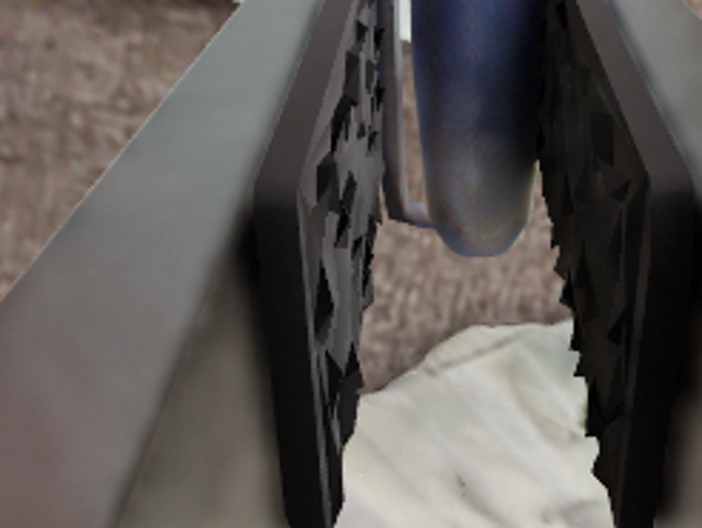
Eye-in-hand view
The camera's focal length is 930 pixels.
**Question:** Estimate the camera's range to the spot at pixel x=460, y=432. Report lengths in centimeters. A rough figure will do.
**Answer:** Somewhere near 19 centimeters.

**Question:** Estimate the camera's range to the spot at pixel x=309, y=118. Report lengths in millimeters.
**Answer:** Roughly 48 millimeters from the viewpoint.

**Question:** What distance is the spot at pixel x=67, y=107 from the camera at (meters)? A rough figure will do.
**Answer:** Around 0.17 meters.

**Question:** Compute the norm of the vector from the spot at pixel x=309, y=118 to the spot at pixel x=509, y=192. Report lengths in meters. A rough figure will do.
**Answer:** Best guess: 0.04 meters.

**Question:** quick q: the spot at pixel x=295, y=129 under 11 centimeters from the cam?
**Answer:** yes

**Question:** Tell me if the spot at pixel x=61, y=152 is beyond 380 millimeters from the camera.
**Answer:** no

